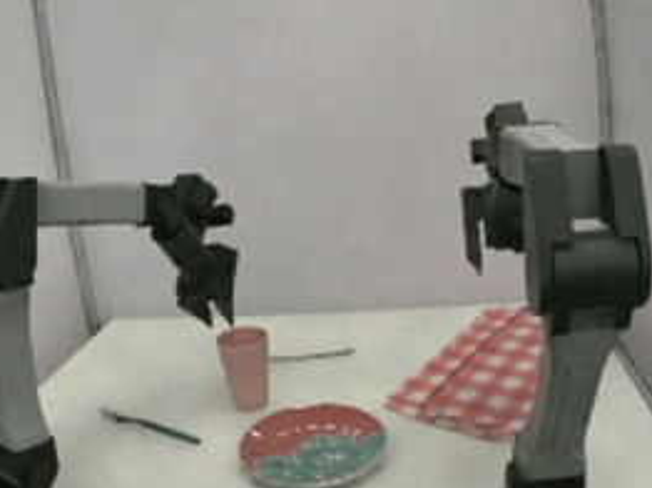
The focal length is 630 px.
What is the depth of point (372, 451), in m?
0.827
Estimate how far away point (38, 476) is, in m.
0.684
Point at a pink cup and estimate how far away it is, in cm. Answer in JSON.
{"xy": [240, 354], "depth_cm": 97.5}
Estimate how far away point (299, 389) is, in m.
1.068
